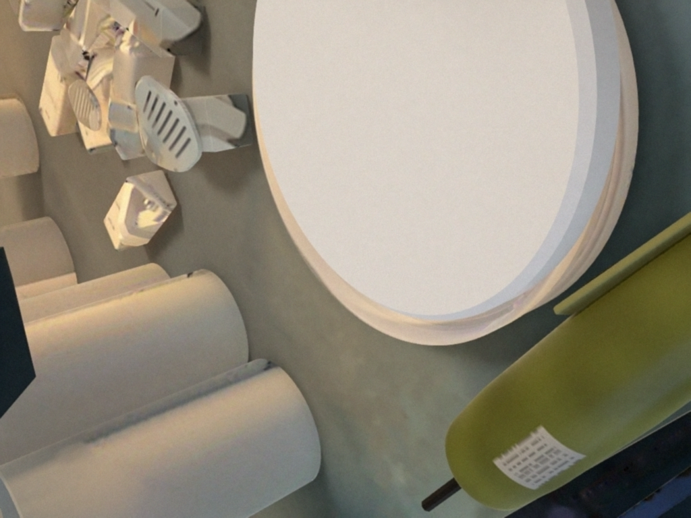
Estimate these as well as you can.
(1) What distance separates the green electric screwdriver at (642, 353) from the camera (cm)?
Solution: Maybe 19.5 centimetres.
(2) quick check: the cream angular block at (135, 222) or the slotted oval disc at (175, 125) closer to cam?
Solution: The slotted oval disc is in front.
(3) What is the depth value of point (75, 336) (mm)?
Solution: 418 millimetres.
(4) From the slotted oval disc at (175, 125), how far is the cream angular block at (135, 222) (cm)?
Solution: Close to 12.9 centimetres.
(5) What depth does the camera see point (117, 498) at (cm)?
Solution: It's roughly 36.2 centimetres from the lens.
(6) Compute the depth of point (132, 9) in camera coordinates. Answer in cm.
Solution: Looks like 41.3 centimetres.
